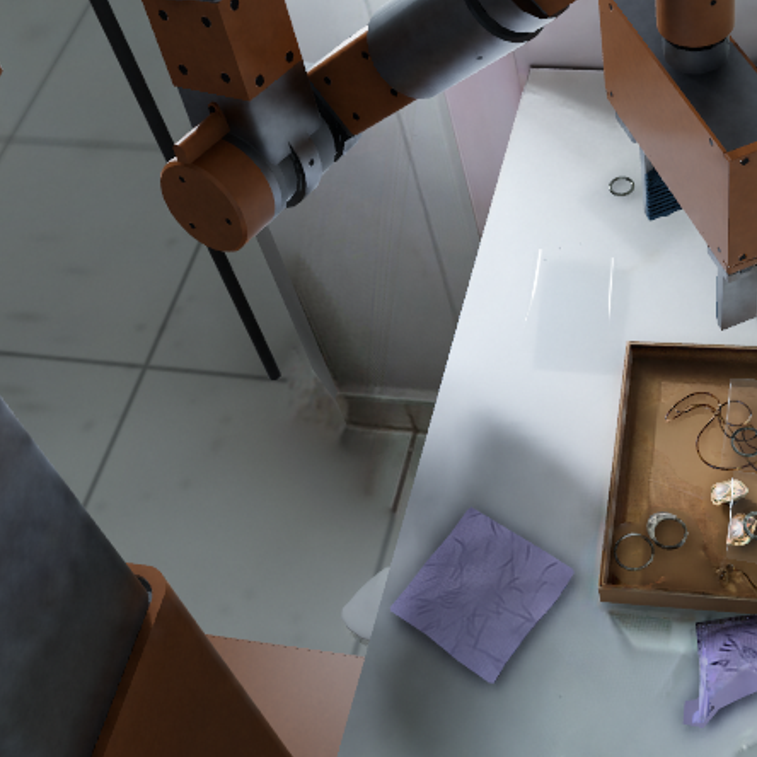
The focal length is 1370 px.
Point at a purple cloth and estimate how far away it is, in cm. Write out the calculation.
Location: (483, 577)
Edges: (441, 646), (523, 537)
Apparent size = √((523 − 441)² + (646 − 537)²) = 136 px
Actual size ≈ 7.6 cm
Distance = focal length × actual size ÷ apparent size = 1370 × 7.6 ÷ 136 = 76.6 cm
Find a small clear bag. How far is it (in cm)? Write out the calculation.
Location: (575, 328)
Edges: (528, 298), (613, 307)
Apparent size = √((613 − 528)² + (307 − 298)²) = 85 px
Actual size ≈ 5.5 cm
Distance = focal length × actual size ÷ apparent size = 1370 × 5.5 ÷ 85 = 88.6 cm
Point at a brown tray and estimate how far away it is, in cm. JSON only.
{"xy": [652, 386], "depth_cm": 82.7}
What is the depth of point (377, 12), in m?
0.734
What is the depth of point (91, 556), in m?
0.694
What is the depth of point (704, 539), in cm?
75.7
